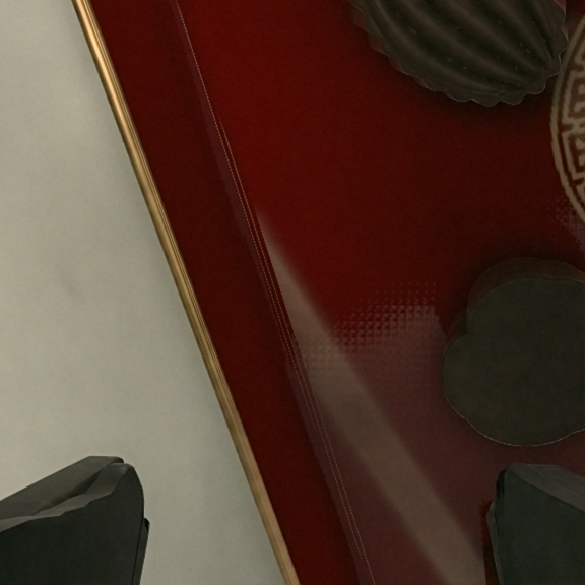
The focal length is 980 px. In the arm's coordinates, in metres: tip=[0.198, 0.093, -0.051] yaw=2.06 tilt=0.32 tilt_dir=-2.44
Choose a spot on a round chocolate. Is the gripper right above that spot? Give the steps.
Round chocolate: pixel (551, 365)
Spot straight below the gripper: (329, 340)
Error right in the image ~ 0.034 m
Error up in the image ~ 0.004 m
Image right, in the arm's axes = (cos(yaw), sin(yaw)) = (cos(2.06), sin(2.06)) = (-0.470, 0.883)
Image up, in the arm's axes = (-sin(yaw), cos(yaw)) = (-0.883, -0.470)
Move = error right * image right + error up * image up = 0.034 * (-0.470, 0.883) + 0.004 * (-0.883, -0.470) = (-0.020, 0.028) m
Goal = tip + move = (0.198, 0.093) + (-0.020, 0.028) = (0.178, 0.121) m
Distance to move = sqrt((-0.020)**2 + 0.028**2) = 0.034 m
Lined up (within 0.02 m)? 0.034 >= 0.02, so no
